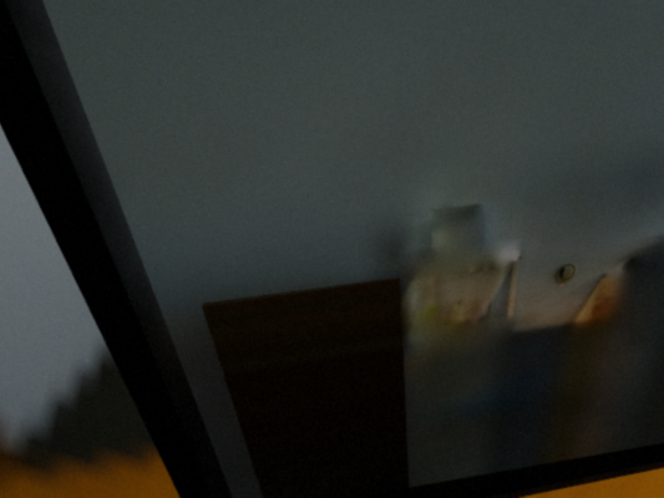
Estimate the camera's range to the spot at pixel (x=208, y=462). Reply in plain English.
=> The depth of the spot at pixel (x=208, y=462) is 1079 millimetres.
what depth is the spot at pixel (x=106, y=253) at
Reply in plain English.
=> Measured from the camera, the spot at pixel (x=106, y=253) is 744 millimetres away.
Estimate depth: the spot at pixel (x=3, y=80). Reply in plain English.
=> From the lens, the spot at pixel (x=3, y=80) is about 614 millimetres away.
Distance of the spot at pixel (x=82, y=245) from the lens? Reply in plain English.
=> The picture puts the spot at pixel (x=82, y=245) at a depth of 735 millimetres.
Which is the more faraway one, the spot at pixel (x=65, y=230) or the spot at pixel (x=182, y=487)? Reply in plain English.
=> Of the two, the spot at pixel (x=65, y=230) and the spot at pixel (x=182, y=487), the farther is the spot at pixel (x=182, y=487).
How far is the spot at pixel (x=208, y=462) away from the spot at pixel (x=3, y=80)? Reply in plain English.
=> From the spot at pixel (x=208, y=462) to the spot at pixel (x=3, y=80) it is 1168 millimetres.
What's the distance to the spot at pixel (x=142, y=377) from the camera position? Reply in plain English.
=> The depth of the spot at pixel (x=142, y=377) is 875 millimetres.
